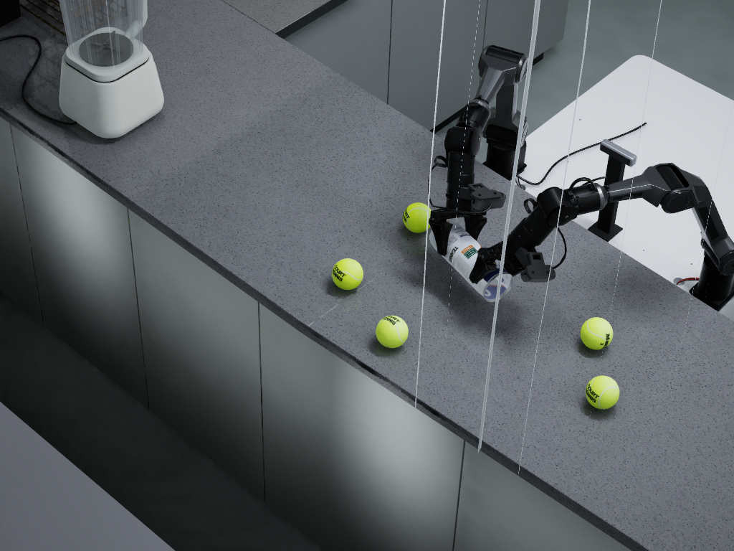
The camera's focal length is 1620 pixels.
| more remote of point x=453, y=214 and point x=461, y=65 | point x=461, y=65 |
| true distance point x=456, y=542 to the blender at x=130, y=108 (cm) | 125 |
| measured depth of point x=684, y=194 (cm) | 328 |
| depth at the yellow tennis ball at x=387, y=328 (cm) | 331 |
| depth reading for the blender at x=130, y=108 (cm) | 377 |
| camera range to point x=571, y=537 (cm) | 319 |
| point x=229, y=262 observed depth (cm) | 353 |
